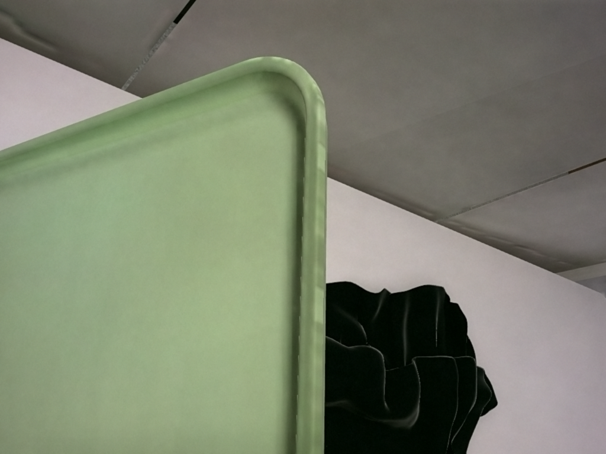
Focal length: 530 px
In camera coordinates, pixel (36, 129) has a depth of 366 millimetres.
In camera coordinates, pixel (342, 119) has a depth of 470 millimetres.
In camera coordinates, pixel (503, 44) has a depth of 380 millimetres.
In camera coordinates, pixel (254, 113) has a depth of 217 millimetres.
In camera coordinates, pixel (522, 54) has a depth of 389 millimetres.
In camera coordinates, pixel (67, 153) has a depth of 264 millimetres.
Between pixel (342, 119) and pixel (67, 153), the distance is 262 millimetres.
